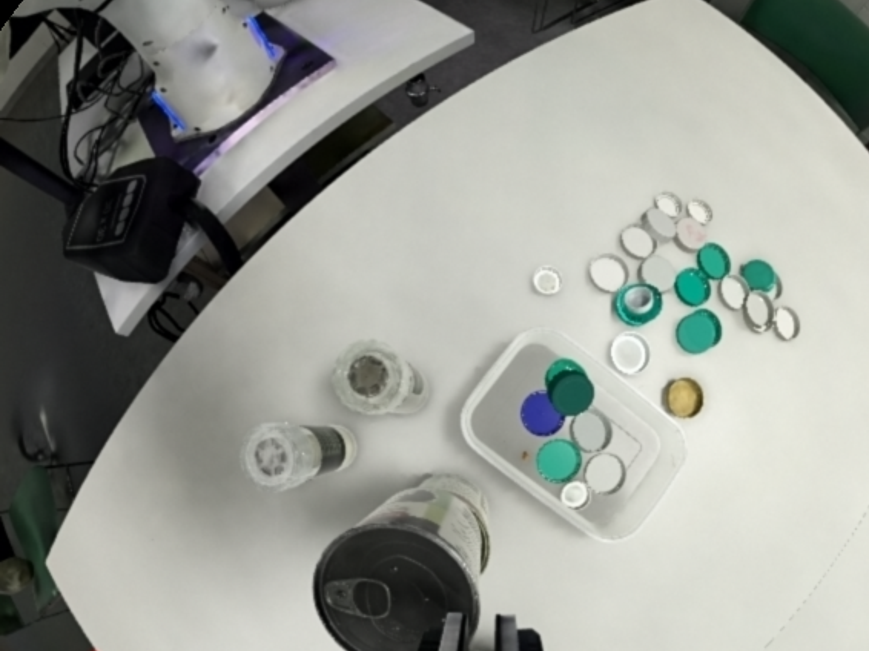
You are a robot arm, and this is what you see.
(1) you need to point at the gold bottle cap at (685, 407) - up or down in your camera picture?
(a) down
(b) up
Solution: b
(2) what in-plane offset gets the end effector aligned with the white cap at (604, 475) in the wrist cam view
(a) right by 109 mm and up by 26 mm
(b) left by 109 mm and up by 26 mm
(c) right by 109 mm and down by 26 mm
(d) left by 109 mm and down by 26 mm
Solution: a
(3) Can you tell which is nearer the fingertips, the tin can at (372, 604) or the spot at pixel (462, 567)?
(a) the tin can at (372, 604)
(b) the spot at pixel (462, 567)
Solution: b
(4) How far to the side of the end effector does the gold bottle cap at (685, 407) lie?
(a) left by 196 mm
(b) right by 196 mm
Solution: b
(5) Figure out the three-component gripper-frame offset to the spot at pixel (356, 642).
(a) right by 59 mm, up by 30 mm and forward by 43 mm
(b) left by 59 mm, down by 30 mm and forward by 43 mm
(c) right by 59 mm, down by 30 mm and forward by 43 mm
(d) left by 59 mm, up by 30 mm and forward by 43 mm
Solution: b
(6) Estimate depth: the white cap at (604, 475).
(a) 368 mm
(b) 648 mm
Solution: a
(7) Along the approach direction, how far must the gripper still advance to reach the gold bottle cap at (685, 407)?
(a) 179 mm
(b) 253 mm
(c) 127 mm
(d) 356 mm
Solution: b
